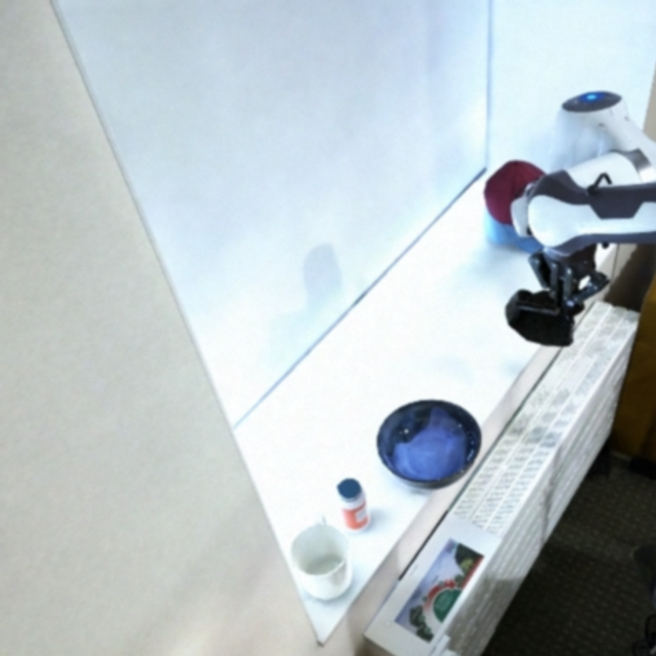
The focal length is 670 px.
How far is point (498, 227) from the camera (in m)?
1.606
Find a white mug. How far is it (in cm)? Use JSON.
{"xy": [316, 556], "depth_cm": 111.7}
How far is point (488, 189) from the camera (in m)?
1.592
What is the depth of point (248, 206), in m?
1.098
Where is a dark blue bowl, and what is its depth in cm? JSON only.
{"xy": [446, 449], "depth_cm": 124.1}
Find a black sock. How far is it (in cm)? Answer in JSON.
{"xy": [541, 321], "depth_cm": 116.0}
